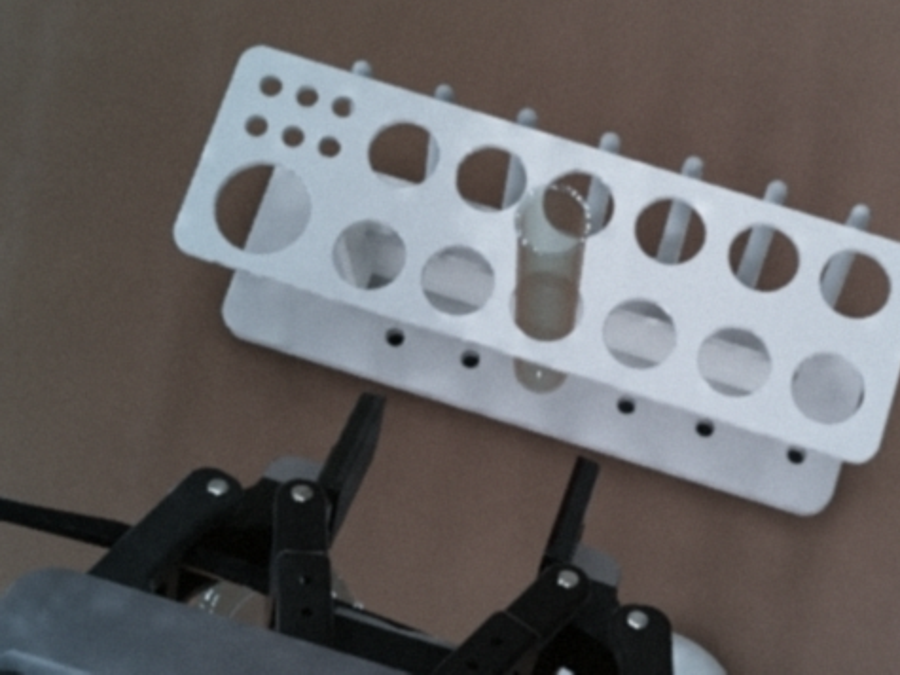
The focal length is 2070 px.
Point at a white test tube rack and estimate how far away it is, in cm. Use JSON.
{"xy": [694, 406], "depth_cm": 60.6}
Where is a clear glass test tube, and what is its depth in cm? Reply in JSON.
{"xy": [546, 275], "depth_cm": 55.2}
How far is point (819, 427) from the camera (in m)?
0.606
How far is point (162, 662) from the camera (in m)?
0.335
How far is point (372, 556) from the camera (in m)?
0.690
